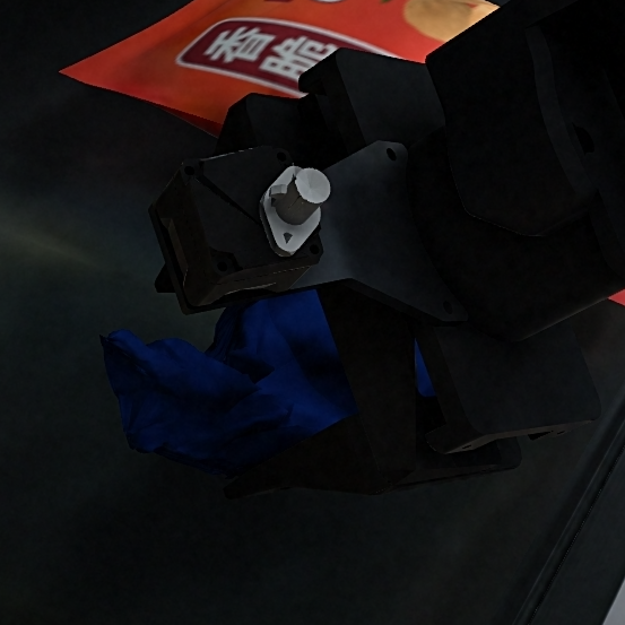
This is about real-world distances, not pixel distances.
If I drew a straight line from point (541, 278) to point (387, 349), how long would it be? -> Just about 41 millimetres.
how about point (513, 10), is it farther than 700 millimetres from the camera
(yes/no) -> no
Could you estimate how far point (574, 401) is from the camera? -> Depth: 400 millimetres.
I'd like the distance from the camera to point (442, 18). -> Roughly 646 millimetres.
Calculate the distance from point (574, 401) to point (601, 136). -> Looks like 77 millimetres.
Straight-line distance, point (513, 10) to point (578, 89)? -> That's roughly 23 millimetres.
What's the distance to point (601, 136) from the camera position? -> Roughly 355 millimetres.
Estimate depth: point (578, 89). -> That's 356 millimetres.
